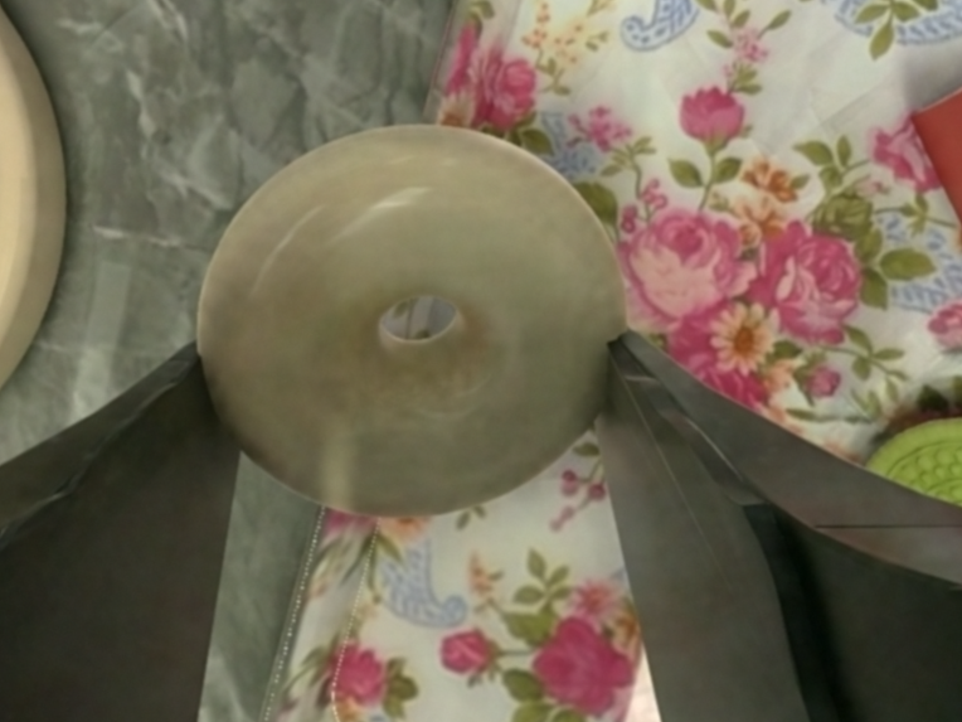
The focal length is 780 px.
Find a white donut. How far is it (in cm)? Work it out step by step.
Pixel: (510, 337)
Opposite edges: (207, 385), (616, 256)
Apparent size = √((616 − 207)² + (385 − 256)²) = 429 px
Real size ≈ 6.7 cm
Depth = focal length × real size ÷ apparent size = 780 × 6.7 ÷ 429 = 12.2 cm
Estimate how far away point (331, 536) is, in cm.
20.0
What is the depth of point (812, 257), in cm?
19.5
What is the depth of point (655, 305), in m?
0.200
